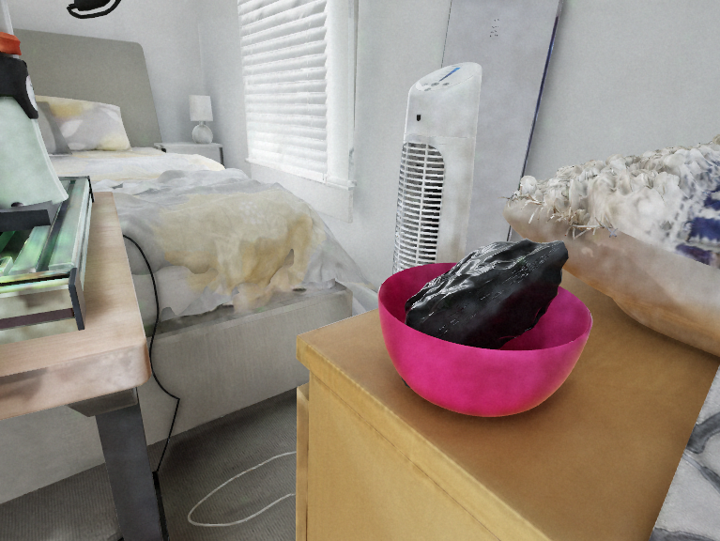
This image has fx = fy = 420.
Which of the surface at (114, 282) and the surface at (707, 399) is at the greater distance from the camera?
Probably the surface at (114, 282).
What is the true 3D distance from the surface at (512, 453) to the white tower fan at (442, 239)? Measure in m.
Best guess: 0.585m.
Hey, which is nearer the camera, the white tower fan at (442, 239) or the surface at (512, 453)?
The nearer one is the surface at (512, 453).
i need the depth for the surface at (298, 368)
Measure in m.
It's 1.215m away.
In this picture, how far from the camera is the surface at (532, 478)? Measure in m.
Depth: 0.192m.
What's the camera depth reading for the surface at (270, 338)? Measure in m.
Close to 1.126m.
